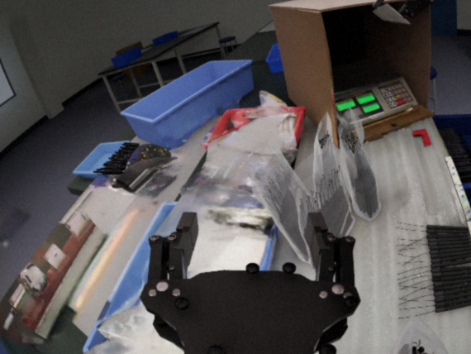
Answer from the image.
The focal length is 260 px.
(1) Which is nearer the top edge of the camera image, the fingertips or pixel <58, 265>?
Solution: the fingertips
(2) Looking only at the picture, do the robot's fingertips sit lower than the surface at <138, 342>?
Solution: no
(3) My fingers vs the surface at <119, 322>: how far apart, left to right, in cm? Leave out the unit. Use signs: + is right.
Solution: -21.7
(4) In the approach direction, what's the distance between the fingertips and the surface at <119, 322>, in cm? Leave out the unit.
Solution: 6.4
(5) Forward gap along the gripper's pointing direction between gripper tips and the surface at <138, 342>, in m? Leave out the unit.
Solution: 0.038
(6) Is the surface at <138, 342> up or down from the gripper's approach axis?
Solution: down
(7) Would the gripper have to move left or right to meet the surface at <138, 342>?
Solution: left
